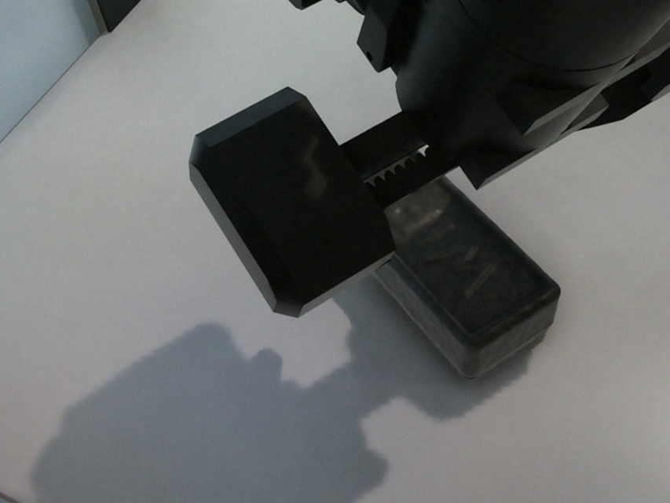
Which sits closer to the camera, point (530, 502) or point (324, 25), in this frame?

Point (530, 502)

Compute the depth of point (605, 207) in camera coordinates.

41.5 cm

Can you estimate how far point (324, 25) is from point (605, 207)?

20.2 cm

Depth-wise, point (415, 354) or point (306, 164): which comes first?

Point (306, 164)

